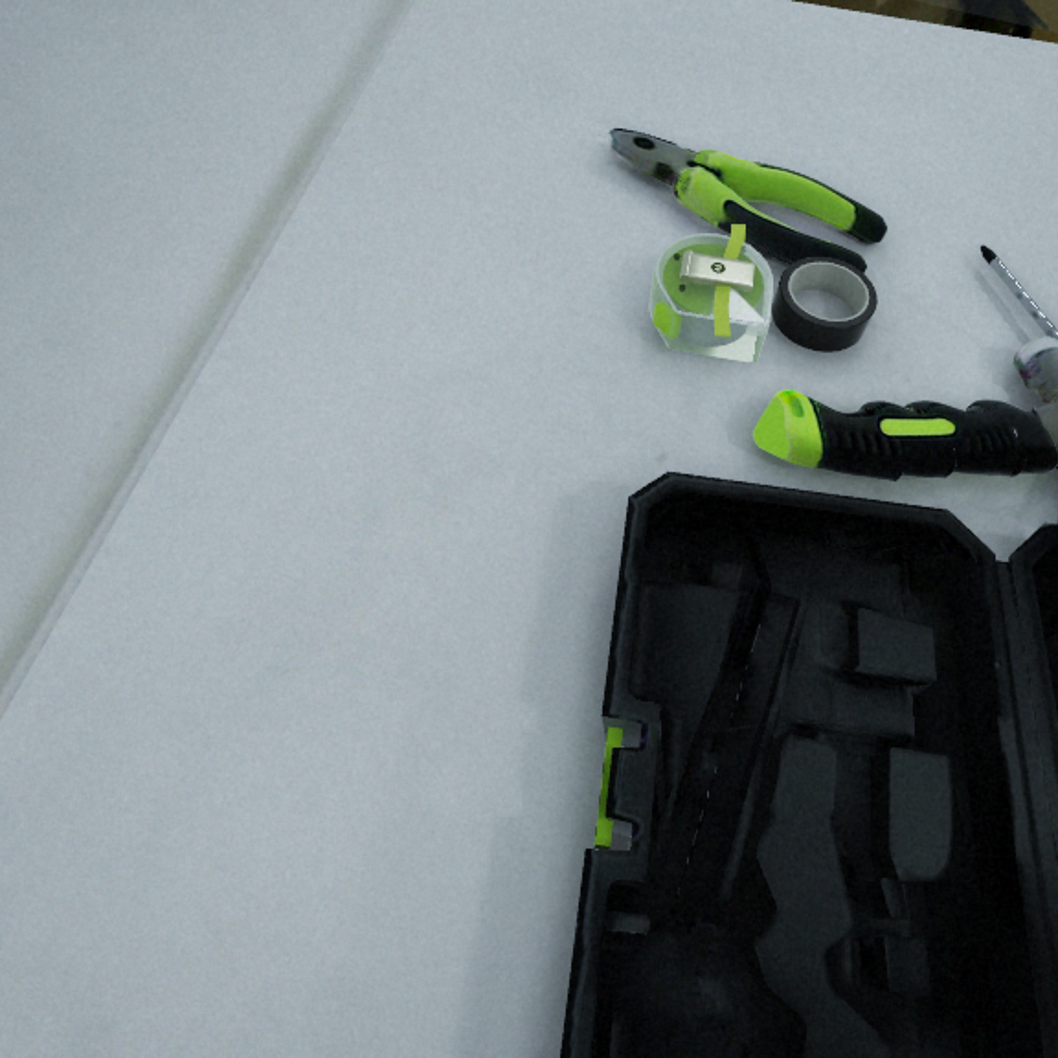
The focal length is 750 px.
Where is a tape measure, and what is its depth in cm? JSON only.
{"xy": [730, 309], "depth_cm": 36.5}
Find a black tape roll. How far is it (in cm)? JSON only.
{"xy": [805, 333], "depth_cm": 38.3}
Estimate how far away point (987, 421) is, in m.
0.349
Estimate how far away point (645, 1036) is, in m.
0.239
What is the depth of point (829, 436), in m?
0.340
